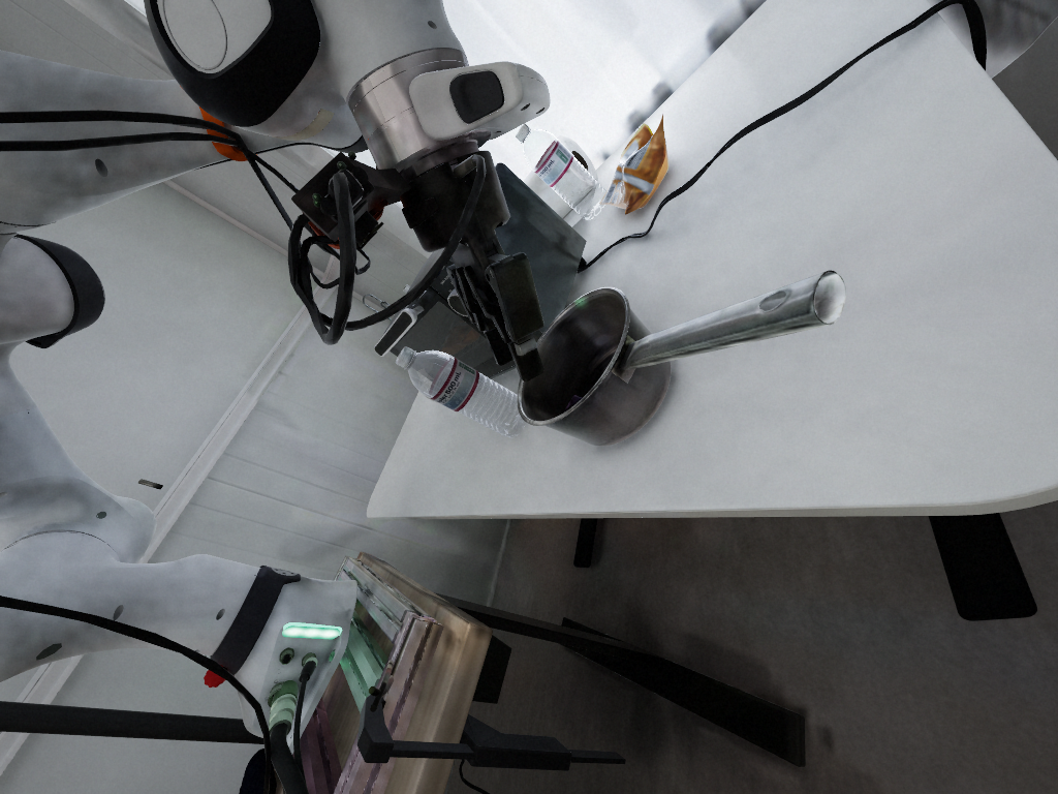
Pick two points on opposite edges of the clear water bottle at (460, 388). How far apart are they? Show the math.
Physical size ~ 17.7 cm
Endpoints: (411, 360), (525, 425)
Apparent size = sqrt((525 - 411)**2 + (425 - 360)**2) = 131 px
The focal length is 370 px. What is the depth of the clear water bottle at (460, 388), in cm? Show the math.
Distance from the camera = focal length * physical size / apparent size = 370 * 17.7 / 131 = 50.0 cm
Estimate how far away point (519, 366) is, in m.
0.313
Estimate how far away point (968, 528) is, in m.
0.631
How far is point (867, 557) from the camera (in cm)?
73.5
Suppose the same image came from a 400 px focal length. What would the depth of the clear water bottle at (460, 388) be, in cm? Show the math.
Distance from the camera = focal length * physical size / apparent size = 400 * 17.7 / 131 = 54.0 cm
